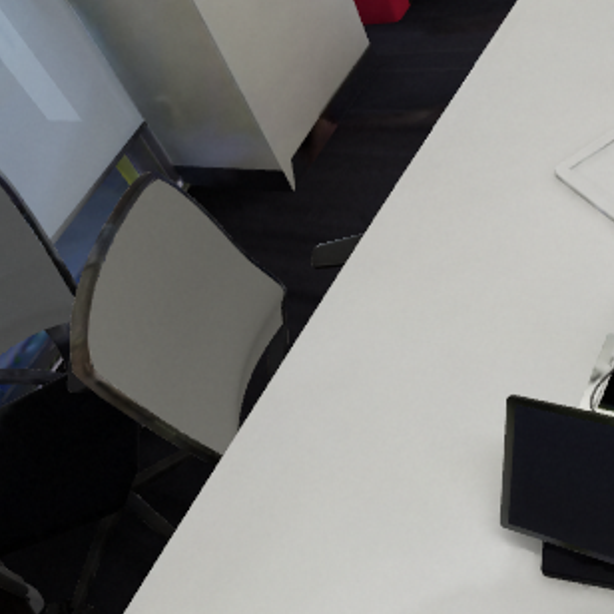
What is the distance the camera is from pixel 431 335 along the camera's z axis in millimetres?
1329

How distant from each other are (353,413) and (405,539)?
0.809 ft

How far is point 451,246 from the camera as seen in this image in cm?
144.6

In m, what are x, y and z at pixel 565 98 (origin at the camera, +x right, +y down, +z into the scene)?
(0.486, -0.387, 1.583)

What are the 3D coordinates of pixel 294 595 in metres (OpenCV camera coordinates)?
(-0.019, 0.414, 1.113)

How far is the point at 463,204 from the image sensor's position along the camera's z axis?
4.936 feet

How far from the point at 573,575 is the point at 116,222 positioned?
0.940 m

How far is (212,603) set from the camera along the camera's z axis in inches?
45.49

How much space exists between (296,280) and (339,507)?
1.586 metres

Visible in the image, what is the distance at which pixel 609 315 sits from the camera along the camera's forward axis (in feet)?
4.001

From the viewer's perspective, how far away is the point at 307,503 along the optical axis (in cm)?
120.7

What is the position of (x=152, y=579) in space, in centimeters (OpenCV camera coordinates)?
(-24.6, 43.3, 122.6)

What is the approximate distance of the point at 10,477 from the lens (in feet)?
6.281

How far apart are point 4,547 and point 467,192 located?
1.293 meters

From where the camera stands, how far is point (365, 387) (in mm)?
1312

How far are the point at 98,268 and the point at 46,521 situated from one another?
73.5cm

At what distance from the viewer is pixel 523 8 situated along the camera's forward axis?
1831 mm
